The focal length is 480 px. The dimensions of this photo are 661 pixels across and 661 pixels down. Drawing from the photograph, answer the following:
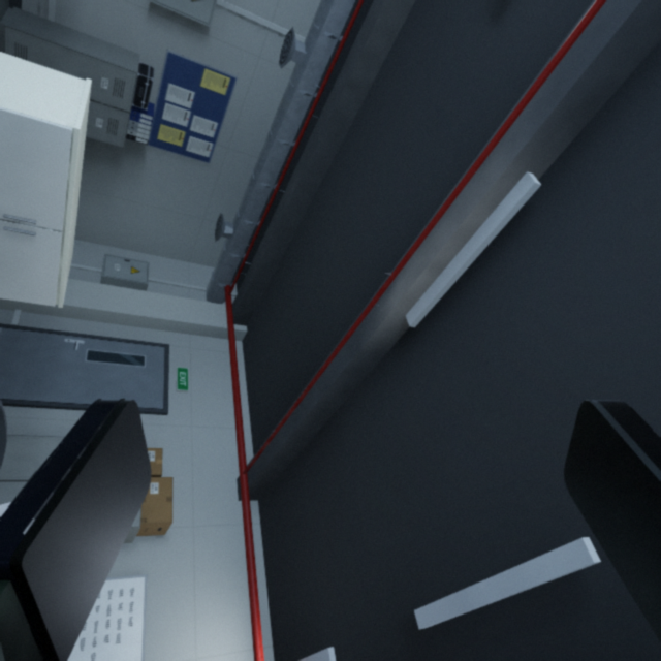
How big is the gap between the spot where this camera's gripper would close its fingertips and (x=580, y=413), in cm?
4.5

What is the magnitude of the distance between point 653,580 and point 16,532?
90 millimetres

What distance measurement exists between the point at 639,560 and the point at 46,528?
0.286 ft

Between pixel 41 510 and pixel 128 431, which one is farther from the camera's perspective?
pixel 128 431

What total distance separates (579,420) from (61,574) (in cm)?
9.1

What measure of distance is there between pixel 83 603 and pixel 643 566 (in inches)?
3.38

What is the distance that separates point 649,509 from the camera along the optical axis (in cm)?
7.3

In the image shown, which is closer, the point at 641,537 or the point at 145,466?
the point at 641,537

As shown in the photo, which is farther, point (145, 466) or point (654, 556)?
point (145, 466)

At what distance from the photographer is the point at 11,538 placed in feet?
0.201

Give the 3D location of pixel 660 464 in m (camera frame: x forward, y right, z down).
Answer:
(0.074, 0.051, 0.021)

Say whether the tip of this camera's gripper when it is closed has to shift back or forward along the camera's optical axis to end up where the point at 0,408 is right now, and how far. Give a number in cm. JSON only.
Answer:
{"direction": "forward", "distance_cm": 131.7}

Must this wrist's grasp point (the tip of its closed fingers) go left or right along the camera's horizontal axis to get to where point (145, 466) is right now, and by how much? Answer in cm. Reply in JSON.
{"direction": "left", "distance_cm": 4.3}

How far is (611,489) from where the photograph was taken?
8.3 cm

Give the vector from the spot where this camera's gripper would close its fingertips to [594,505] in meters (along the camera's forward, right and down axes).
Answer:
(-0.020, 0.043, 0.016)

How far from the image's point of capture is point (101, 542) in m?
0.079

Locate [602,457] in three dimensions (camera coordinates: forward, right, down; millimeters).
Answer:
(86, 48, 22)

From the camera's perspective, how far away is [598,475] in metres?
0.087

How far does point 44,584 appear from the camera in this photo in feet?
0.208

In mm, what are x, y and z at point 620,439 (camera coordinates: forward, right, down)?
(81, 48, 18)

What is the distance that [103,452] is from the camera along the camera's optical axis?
0.261 ft

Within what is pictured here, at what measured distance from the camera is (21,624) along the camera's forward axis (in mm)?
61

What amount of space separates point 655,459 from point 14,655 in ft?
0.306

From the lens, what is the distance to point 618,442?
81 millimetres
